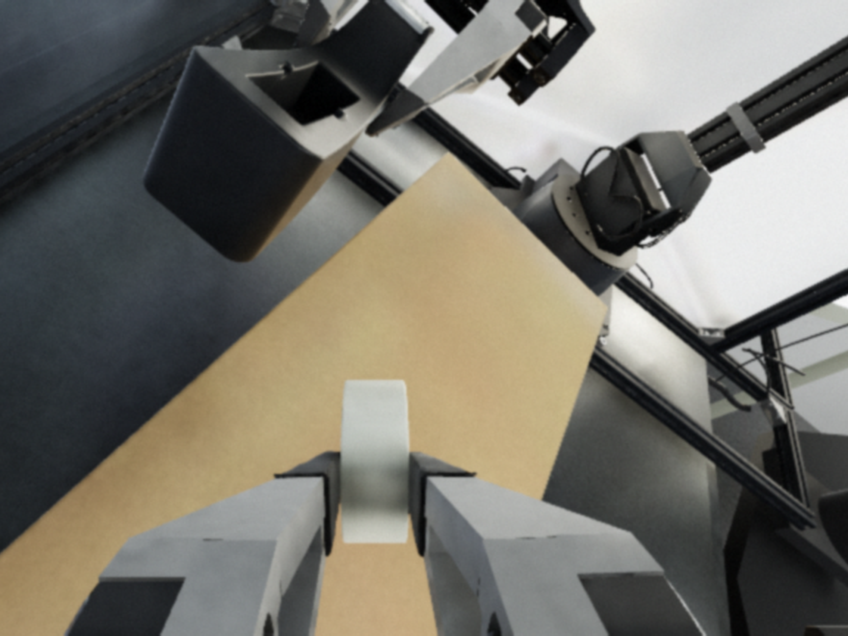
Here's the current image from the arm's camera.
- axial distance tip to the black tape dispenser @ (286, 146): 4.9 centimeters
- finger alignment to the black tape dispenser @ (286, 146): 2.9 centimeters to the left, 8.9 centimeters up
